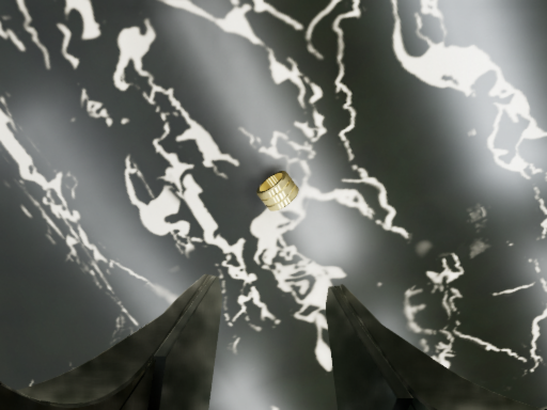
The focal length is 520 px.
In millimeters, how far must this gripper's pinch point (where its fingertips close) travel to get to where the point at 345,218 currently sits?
59

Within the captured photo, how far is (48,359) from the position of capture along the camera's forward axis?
0.748ft

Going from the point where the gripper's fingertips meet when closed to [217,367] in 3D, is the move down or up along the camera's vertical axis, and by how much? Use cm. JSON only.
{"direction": "down", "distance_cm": 5.1}

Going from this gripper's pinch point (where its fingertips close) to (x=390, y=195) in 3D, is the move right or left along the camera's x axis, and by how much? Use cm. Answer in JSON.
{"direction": "right", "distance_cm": 4.3}

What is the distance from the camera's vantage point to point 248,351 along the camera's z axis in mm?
224

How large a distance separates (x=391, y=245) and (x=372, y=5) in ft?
0.286

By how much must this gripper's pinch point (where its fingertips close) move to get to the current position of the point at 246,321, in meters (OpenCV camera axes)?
(-0.011, 0.029, 0.071)

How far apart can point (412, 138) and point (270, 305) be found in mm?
87

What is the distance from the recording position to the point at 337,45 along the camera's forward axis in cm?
16.8

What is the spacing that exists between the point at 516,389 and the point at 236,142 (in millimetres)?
165

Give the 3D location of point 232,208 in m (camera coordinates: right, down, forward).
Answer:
(-0.015, 0.001, 0.194)

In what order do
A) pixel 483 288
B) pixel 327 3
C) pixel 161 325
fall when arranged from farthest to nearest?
1. pixel 483 288
2. pixel 327 3
3. pixel 161 325

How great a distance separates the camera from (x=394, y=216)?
19.4 centimetres

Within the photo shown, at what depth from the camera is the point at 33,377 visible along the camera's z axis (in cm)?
23.3

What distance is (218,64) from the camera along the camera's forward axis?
0.561 ft

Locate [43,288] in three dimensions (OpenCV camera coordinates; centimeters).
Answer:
(-9.4, 3.4, 21.2)

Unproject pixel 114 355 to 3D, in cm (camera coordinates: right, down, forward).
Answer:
(-2.7, 2.6, 9.0)

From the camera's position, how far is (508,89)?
0.173m

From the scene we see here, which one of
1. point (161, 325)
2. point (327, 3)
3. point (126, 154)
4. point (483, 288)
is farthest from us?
point (483, 288)

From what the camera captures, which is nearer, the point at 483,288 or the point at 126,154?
the point at 126,154

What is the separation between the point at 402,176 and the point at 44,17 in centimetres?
13.1

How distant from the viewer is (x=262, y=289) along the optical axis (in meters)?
0.210

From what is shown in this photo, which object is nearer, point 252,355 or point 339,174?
point 339,174

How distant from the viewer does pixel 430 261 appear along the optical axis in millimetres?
202

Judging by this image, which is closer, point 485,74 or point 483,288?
point 485,74

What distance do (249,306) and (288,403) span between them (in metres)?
0.056

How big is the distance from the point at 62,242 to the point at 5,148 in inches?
1.60
